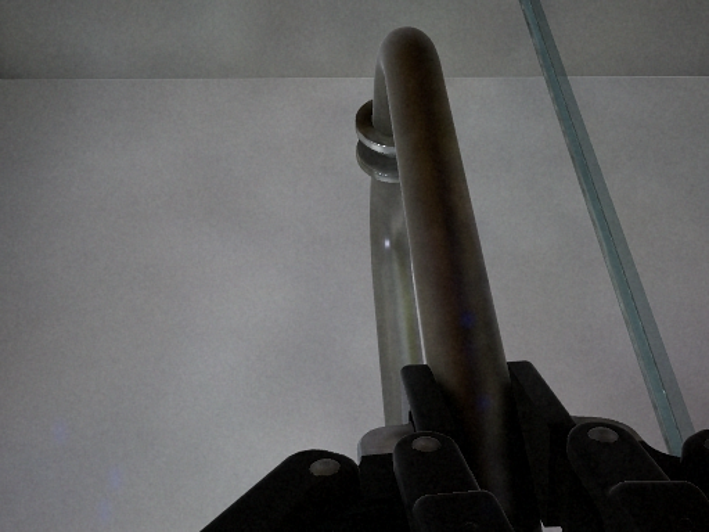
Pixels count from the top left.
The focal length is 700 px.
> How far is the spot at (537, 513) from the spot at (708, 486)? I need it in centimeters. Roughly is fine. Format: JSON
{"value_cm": 4}
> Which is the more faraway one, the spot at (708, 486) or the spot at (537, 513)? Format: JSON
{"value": "spot at (537, 513)"}
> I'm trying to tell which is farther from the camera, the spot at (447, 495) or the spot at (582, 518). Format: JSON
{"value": "spot at (582, 518)"}
